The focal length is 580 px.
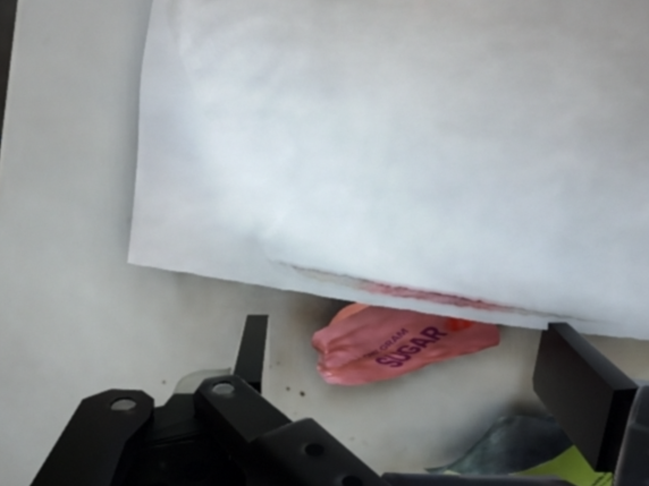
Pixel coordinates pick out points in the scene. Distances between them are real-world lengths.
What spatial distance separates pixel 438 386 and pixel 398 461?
0.035 m

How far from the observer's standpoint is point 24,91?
148 millimetres

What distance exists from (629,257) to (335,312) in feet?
0.275

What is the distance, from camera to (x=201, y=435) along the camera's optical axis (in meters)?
0.108

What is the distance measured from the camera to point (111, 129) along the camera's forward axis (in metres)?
0.153

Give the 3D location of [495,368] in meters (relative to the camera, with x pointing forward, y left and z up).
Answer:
(0.189, -0.056, -0.041)

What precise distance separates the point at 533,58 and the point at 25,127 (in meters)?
0.132

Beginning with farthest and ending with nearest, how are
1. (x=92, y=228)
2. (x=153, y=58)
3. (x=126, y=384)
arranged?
(x=126, y=384)
(x=92, y=228)
(x=153, y=58)

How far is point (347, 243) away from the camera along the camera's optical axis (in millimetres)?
150

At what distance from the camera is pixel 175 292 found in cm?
17.3

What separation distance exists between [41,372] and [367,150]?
126 millimetres

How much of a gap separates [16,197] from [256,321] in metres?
0.076

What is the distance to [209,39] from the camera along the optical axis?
0.141 m

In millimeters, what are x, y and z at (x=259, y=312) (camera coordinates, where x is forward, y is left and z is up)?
(177, 20, -21)

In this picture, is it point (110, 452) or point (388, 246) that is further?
point (388, 246)

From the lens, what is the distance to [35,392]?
186 millimetres

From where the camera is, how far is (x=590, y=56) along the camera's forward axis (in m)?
0.149

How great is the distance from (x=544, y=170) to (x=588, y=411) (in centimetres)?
6.2

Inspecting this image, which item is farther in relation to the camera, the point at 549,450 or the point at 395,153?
the point at 549,450

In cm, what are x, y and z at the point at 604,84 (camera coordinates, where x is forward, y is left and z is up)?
(15.1, -7.1, 4.0)

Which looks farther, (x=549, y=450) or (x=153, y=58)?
(x=549, y=450)

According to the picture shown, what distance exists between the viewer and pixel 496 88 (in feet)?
0.490

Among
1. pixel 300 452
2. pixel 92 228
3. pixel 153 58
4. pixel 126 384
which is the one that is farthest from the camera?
pixel 126 384
